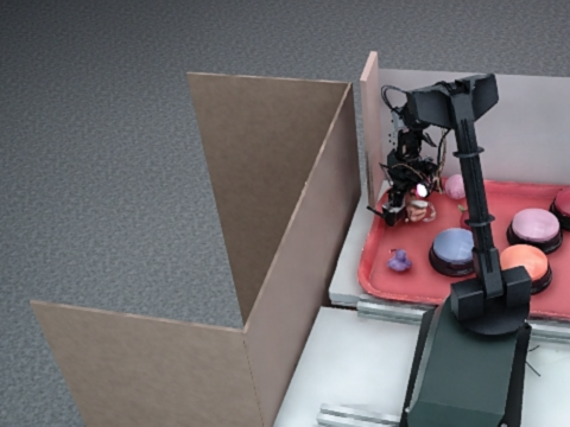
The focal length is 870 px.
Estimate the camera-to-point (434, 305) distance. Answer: 4.3 ft
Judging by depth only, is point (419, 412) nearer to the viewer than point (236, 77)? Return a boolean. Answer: true
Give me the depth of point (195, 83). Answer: 5.1 ft
